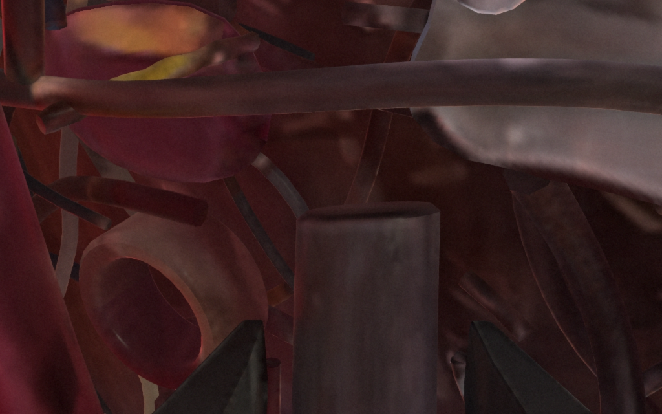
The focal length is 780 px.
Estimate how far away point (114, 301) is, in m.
0.147
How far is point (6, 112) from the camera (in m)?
0.160
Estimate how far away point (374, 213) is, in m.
0.104
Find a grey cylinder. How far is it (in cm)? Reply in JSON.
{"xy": [367, 316], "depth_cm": 10.3}
